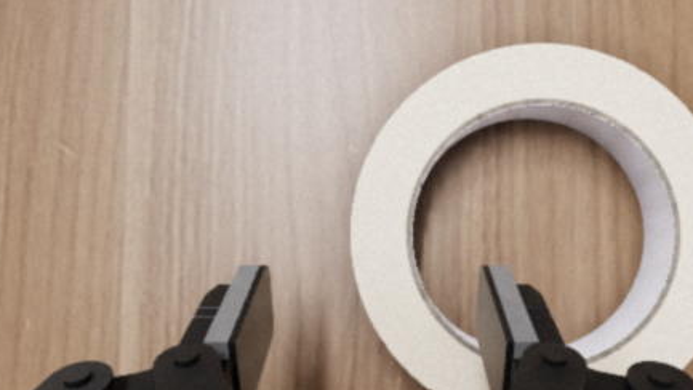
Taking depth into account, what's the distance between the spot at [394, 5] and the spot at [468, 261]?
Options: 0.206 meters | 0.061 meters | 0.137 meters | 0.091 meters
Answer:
0.091 meters
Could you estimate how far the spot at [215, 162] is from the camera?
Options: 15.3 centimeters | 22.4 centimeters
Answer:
22.4 centimeters
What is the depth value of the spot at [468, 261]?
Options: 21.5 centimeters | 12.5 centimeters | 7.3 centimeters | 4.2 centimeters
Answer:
21.5 centimeters
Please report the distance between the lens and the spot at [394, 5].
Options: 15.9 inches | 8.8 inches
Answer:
8.8 inches
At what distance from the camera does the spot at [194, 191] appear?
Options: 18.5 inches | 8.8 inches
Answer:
8.8 inches
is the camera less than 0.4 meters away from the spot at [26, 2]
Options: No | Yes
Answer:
Yes
